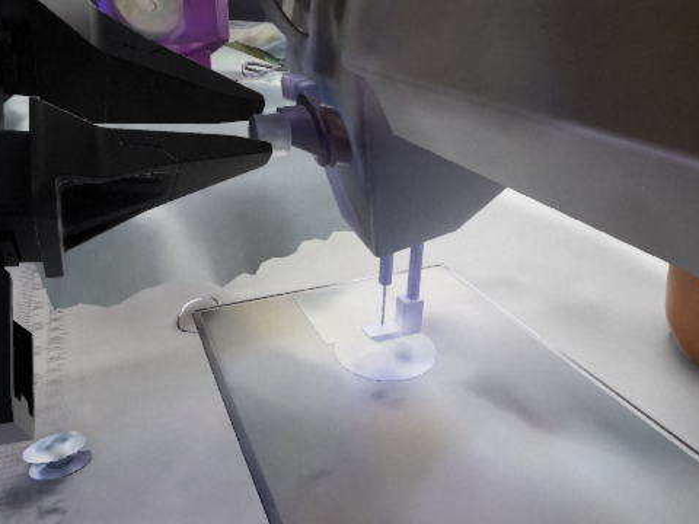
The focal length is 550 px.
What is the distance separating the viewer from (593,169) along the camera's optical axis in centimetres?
9.7

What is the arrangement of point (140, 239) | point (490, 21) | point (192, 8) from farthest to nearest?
point (192, 8), point (140, 239), point (490, 21)

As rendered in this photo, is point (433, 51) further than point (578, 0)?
Yes

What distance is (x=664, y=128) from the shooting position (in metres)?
0.077

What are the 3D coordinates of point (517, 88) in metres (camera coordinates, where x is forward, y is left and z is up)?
(0.105, -0.033, 0.034)

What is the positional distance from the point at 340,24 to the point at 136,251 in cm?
18.3

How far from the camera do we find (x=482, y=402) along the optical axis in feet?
0.845

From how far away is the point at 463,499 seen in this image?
8.10 inches

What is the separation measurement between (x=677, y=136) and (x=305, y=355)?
235mm

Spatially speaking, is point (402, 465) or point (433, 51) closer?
point (433, 51)

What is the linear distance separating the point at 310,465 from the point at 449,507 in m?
0.057

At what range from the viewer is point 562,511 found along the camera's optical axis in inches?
7.92

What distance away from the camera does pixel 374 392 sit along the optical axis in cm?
26.3

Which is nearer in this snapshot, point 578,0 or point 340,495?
point 578,0

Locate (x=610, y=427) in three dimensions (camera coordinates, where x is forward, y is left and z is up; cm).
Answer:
(24.3, -12.0, -7.6)

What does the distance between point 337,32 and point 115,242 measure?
0.599 feet

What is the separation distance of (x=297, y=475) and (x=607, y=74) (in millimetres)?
184

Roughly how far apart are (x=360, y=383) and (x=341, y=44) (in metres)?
0.157

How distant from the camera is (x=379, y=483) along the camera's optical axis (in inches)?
8.37

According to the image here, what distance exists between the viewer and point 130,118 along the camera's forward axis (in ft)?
0.651

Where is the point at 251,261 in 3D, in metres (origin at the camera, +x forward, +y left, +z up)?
(0.360, 0.063, 0.000)

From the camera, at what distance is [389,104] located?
171mm

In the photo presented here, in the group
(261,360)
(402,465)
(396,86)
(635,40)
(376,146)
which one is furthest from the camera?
(261,360)
